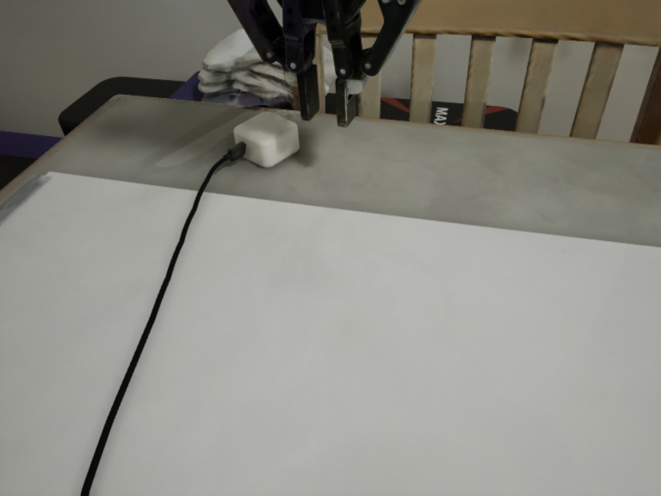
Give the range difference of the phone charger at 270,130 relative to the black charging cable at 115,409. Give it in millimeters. 173
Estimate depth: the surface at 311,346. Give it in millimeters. 305
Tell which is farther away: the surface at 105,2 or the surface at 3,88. surface at 3,88
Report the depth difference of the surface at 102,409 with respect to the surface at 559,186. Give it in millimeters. -142
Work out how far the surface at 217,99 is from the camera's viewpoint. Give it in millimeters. 1130
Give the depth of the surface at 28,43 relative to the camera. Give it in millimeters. 1584
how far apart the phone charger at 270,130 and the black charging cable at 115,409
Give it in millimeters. 264
